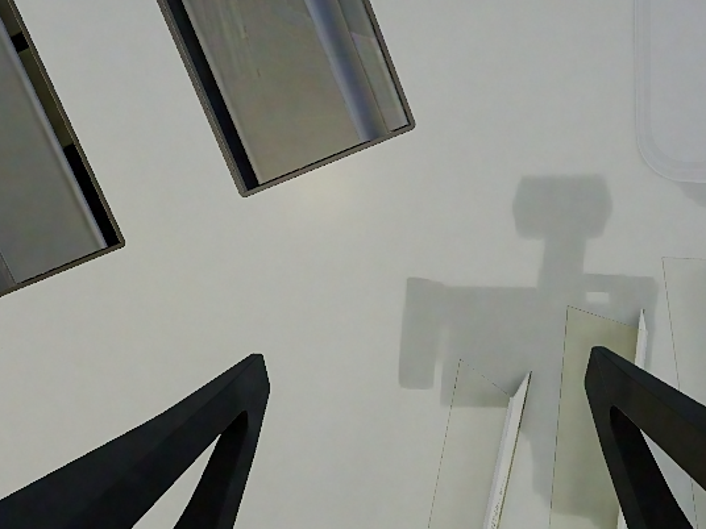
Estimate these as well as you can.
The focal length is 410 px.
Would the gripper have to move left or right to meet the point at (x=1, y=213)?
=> That's left.
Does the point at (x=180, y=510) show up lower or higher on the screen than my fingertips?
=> The point at (x=180, y=510) is lower in the image.
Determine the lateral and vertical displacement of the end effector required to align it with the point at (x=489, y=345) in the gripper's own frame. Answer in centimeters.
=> You'd move 4.5 centimeters right and 9.2 centimeters down.
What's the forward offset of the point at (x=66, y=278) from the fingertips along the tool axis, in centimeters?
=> Approx. 13.0 centimeters.
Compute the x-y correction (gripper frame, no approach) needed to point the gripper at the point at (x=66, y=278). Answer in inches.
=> The alignment correction needed for the point at (x=66, y=278) in the gripper's own frame is 9.0 inches left and 2.4 inches down.
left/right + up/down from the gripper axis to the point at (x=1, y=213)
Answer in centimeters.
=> It's 26.9 centimeters left and 2.2 centimeters down in the gripper's frame.
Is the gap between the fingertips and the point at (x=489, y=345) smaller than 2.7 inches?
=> Nope
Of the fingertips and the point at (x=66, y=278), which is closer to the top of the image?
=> The point at (x=66, y=278) is closer to the top edge than the fingertips.
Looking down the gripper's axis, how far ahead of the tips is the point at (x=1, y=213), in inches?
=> That'd be 5.7 inches.
